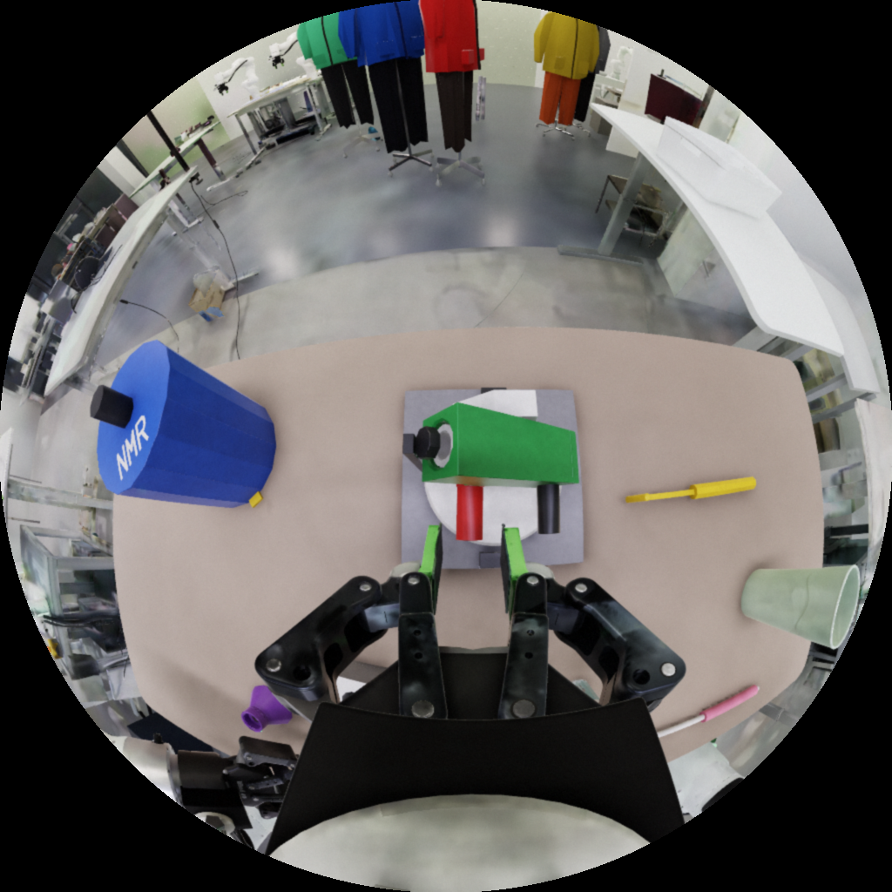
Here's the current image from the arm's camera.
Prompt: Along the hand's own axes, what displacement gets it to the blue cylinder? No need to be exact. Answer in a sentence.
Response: To land the fingertips on the blue cylinder, translate the gripper 21 cm left, 6 cm up and 2 cm forward.

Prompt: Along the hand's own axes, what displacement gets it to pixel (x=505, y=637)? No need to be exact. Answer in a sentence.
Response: To land the fingertips on pixel (x=505, y=637), translate the gripper 4 cm right, 16 cm down and 6 cm forward.

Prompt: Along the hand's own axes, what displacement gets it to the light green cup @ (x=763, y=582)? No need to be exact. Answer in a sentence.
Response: To land the fingertips on the light green cup @ (x=763, y=582), translate the gripper 37 cm right, 12 cm down and 3 cm forward.

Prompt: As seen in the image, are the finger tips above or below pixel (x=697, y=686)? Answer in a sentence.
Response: The finger tips appear above pixel (x=697, y=686) in the image.

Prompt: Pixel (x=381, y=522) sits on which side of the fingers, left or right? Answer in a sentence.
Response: Relative to the gripper, pixel (x=381, y=522) is on the left.

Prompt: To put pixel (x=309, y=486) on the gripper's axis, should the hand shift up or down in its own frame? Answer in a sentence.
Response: To aim directly at pixel (x=309, y=486), the end effector must shift, in its own frame, down.

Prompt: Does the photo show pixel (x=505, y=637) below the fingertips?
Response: Yes.

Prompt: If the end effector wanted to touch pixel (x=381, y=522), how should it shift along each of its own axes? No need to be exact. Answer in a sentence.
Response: In the gripper frame, the offset from the fingertips to pixel (x=381, y=522) is 8 cm left, 6 cm down and 11 cm forward.

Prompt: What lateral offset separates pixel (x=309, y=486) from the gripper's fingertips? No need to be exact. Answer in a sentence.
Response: With respect to the gripper tips, the lateral displacement of pixel (x=309, y=486) is 16 cm left.

